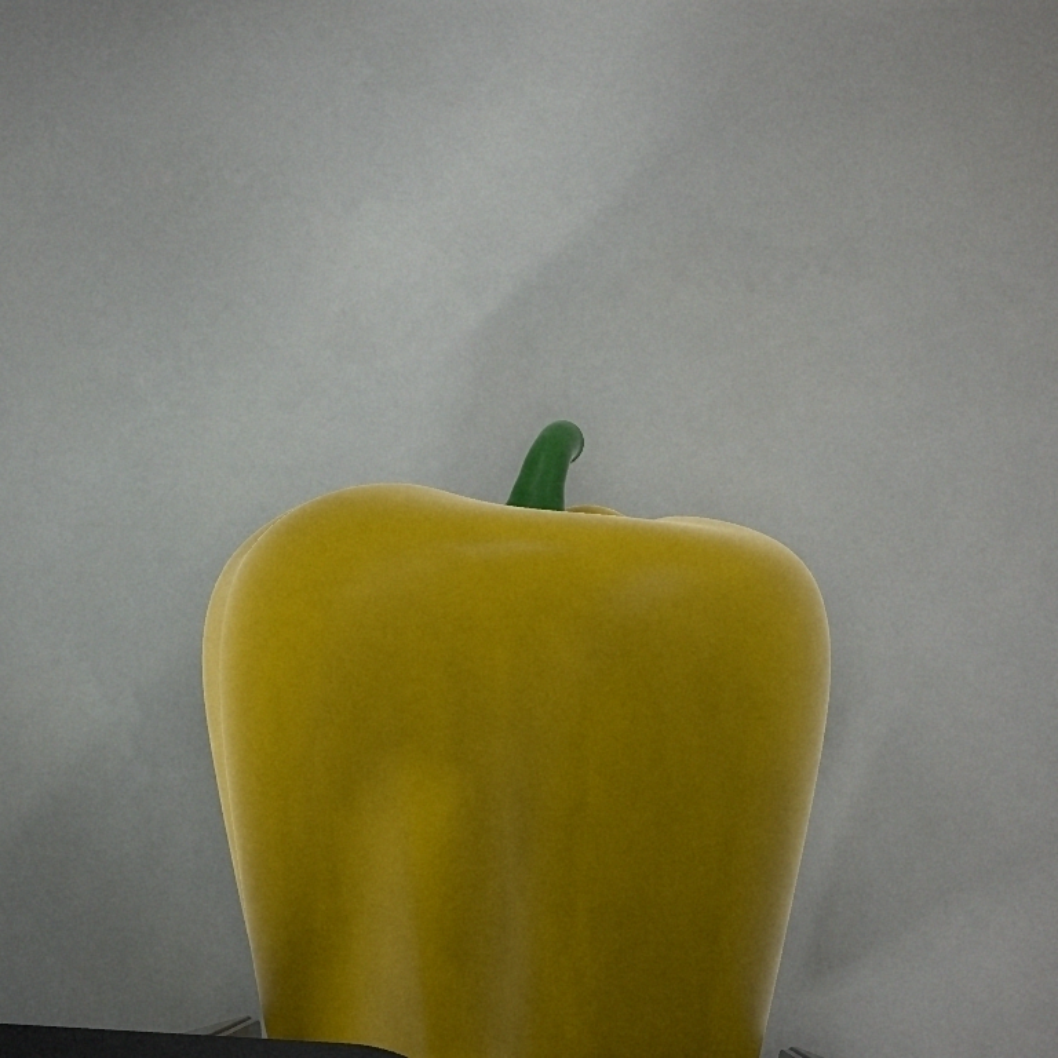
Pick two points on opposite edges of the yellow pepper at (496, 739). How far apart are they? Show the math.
True size ≈ 7.4 cm
Edges: (209, 739), (823, 739)
Size in the image = 823 - 209 = 614 px
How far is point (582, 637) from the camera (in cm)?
10.5
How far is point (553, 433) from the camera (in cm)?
15.8
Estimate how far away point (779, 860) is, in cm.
11.8
